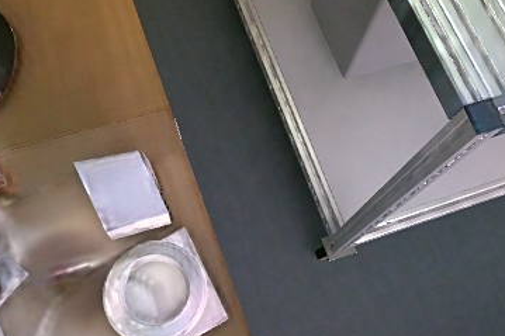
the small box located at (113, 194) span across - 8 cm
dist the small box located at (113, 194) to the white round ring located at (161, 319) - 15 cm
